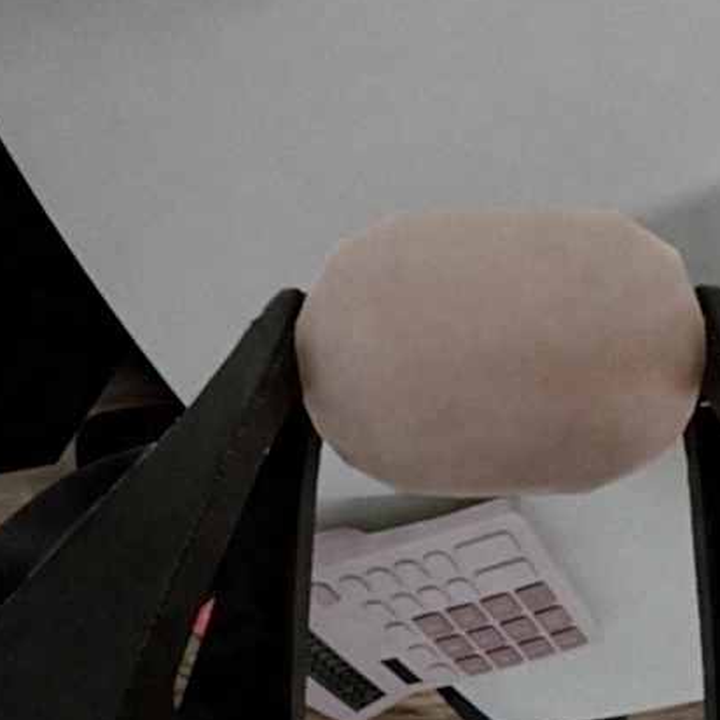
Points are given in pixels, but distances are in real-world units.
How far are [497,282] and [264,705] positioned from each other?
0.214 ft

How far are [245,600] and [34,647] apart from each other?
4.3 centimetres

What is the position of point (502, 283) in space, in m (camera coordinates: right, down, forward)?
(0.016, -0.008, 0.082)

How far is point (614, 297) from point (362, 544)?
245mm

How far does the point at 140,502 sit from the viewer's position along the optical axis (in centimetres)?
7.1

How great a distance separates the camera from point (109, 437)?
84.8 cm

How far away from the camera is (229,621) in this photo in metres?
0.099

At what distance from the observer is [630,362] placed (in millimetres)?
78

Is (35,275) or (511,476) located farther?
(35,275)

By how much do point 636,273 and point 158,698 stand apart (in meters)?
0.067

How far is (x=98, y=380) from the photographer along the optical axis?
928mm

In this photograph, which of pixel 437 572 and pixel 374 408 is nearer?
pixel 374 408

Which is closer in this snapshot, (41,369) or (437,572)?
(437,572)

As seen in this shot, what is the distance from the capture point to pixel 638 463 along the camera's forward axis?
88 millimetres

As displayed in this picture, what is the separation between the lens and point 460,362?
0.081 metres

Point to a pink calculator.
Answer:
[493, 596]

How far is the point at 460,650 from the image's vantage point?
341mm

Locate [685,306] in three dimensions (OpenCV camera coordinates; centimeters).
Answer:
(3.8, -0.5, 8.2)
